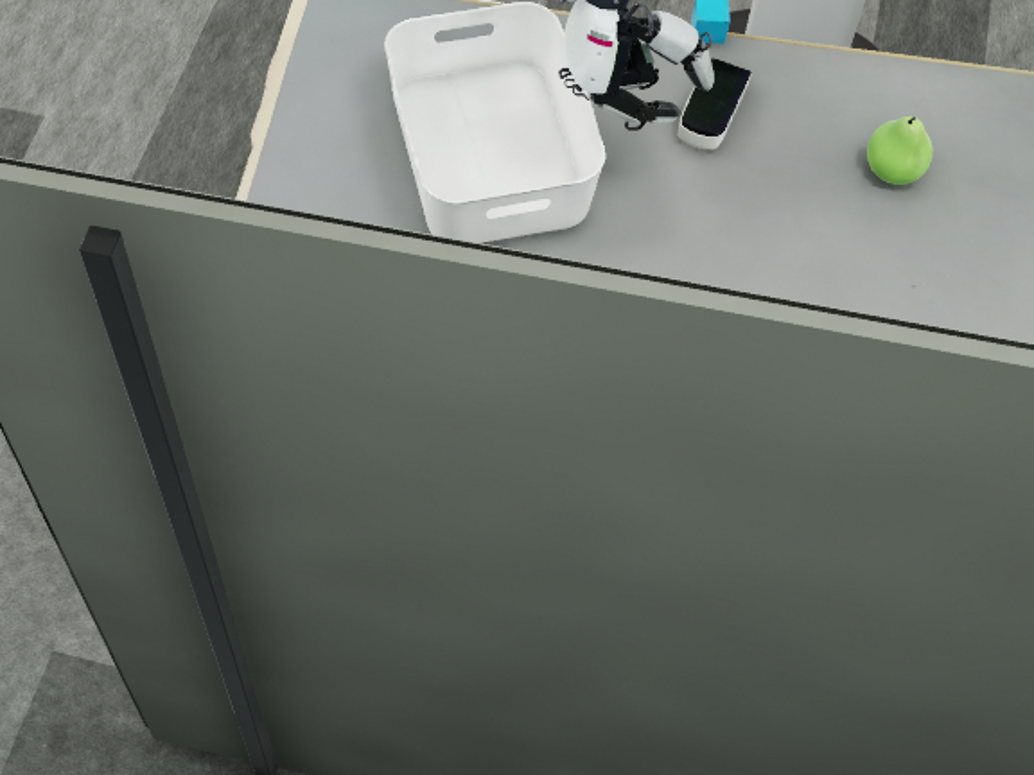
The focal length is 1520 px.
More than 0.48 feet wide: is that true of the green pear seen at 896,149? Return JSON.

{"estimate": false}

